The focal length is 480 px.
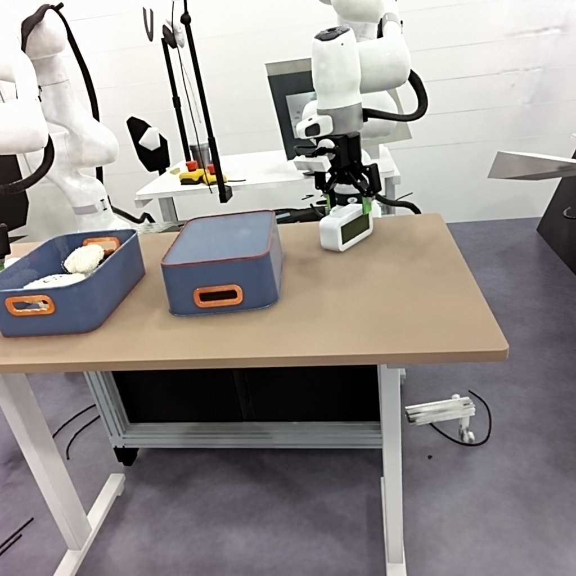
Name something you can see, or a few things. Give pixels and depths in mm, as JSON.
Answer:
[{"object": "blue basket", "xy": [208, 242], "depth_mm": 877}, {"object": "cream white plush", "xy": [82, 256], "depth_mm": 929}, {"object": "white box", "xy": [341, 226], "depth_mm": 986}]

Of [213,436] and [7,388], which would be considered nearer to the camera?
[7,388]

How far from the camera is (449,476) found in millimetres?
1559

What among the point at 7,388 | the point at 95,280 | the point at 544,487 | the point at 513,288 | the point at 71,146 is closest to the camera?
the point at 95,280

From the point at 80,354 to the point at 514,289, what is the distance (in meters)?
2.431

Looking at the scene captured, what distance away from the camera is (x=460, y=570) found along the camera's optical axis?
1282 mm

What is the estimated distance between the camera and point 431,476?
5.134 feet

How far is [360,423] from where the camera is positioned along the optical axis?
158.0 cm

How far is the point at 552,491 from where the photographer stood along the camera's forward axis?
1.465 m

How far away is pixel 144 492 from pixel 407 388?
1.074 m

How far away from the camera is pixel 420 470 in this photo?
1592mm

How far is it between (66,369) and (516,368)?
1.833m

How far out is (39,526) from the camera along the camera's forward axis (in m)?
1.558

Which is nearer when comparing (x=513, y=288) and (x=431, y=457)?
(x=431, y=457)

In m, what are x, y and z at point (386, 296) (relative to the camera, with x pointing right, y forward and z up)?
(0.165, 0.805, -0.015)

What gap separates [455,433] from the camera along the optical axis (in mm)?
1721

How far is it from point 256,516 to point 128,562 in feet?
1.282

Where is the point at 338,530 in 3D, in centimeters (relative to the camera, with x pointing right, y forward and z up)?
(15.1, 142.8, -72.0)
